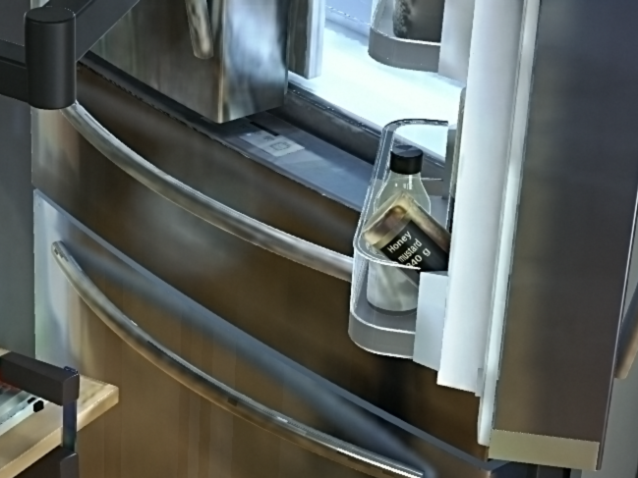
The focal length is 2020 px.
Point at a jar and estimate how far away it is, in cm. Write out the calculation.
Pixel: (403, 245)
Edge pixels: (395, 224), (444, 270)
Apparent size = √((444 - 395)² + (270 - 224)²) = 67 px
Real size ≈ 6.0 cm
Depth = focal length · real size / apparent size = 2020 · 6.0 / 67 = 180.9 cm
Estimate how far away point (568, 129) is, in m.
1.64
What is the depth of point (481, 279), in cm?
175.8
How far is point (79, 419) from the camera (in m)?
2.08
